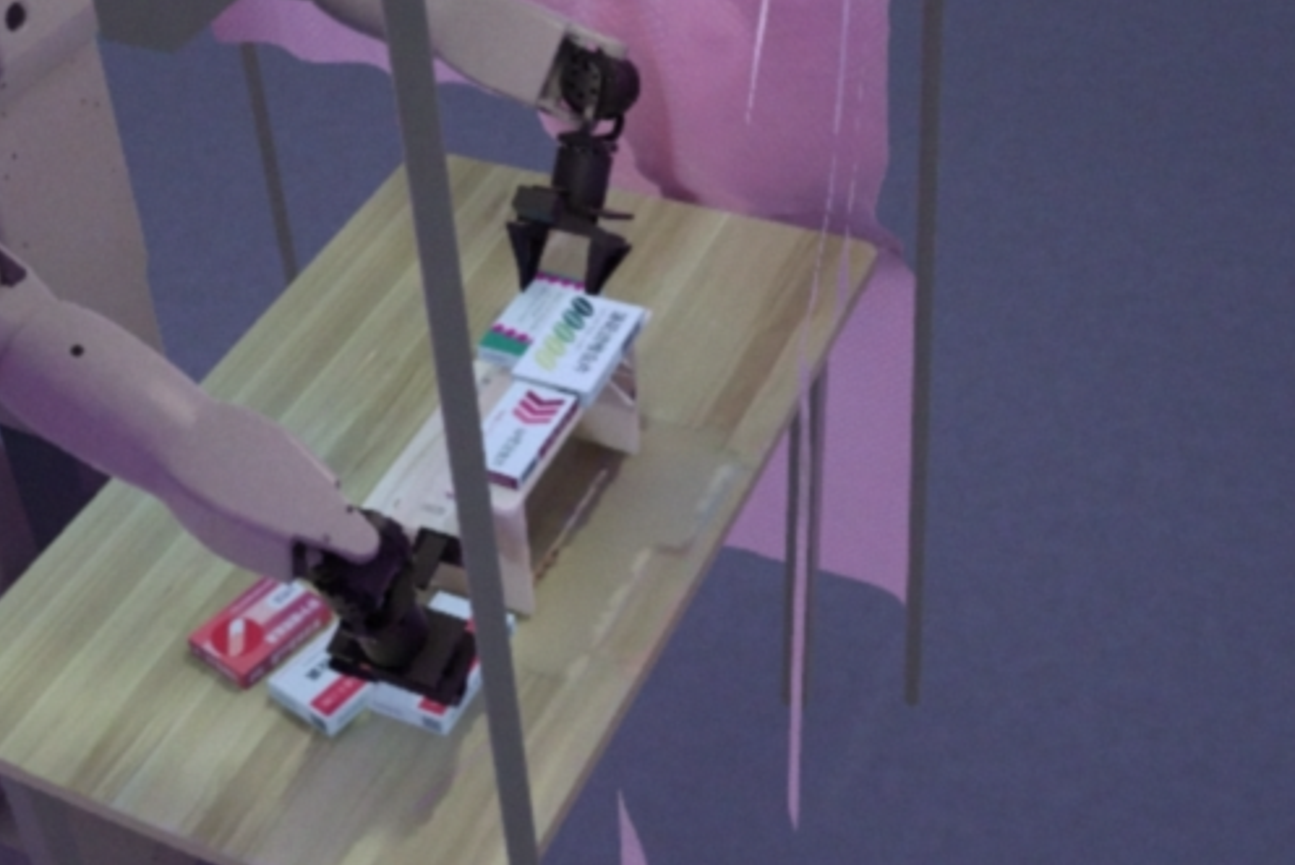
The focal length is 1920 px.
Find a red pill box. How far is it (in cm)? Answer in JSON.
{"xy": [285, 618], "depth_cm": 176.6}
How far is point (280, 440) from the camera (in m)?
1.47
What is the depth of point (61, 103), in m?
1.80
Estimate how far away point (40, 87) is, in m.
1.77
